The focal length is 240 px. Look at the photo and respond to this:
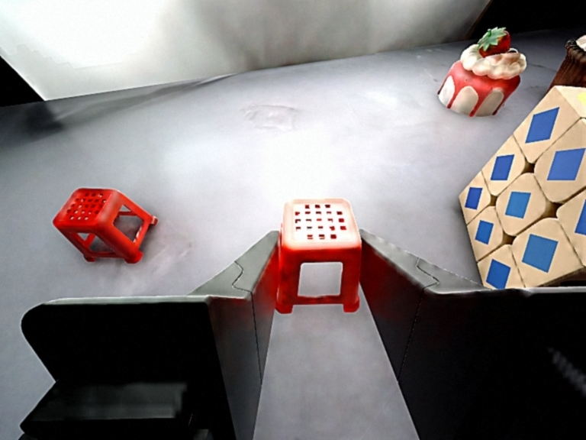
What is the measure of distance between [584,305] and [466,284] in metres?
0.024

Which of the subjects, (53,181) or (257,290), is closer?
(257,290)

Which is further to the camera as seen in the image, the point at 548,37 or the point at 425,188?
the point at 548,37

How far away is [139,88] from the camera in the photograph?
0.296 meters

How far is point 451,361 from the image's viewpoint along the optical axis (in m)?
0.052

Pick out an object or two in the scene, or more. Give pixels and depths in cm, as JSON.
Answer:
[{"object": "red toy stool", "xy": [348, 252], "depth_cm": 8.5}]

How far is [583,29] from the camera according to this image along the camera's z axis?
0.394 metres

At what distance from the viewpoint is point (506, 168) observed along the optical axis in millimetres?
148

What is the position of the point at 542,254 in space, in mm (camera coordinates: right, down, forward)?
(121, 17, 117)

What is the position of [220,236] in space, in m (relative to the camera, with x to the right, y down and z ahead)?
(-0.053, 0.012, 0.176)

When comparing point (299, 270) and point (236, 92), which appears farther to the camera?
point (236, 92)

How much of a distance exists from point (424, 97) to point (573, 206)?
0.224 meters

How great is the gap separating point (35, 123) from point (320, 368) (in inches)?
14.31

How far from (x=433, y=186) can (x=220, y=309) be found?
0.694ft

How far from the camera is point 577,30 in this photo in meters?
0.392

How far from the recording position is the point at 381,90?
29.0cm

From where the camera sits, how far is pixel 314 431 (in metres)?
0.115

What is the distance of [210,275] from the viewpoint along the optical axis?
6.27 inches
